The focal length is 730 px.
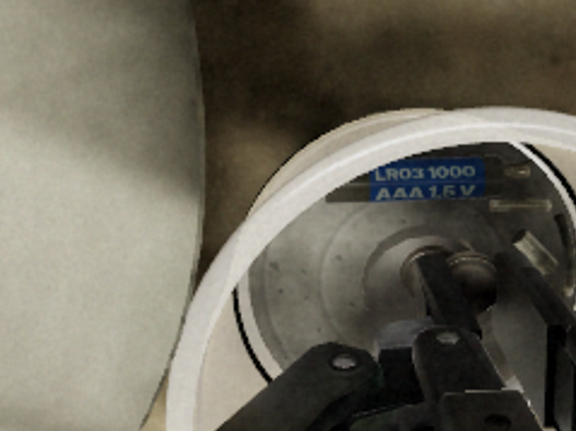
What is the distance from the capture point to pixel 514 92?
0.182m

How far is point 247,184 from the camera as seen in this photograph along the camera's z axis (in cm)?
19.1

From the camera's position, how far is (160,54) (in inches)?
4.31

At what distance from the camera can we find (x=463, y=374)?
0.115 meters

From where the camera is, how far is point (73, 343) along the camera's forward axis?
122mm

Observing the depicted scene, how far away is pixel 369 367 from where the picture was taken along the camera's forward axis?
0.390 feet

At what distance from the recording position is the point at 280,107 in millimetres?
184

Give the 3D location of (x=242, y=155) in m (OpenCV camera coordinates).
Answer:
(-0.012, -0.016, 0.188)

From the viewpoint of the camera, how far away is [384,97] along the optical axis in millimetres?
183

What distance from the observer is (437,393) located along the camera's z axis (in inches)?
4.36

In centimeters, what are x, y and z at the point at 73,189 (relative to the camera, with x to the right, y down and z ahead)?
(-3.4, -0.5, 11.5)
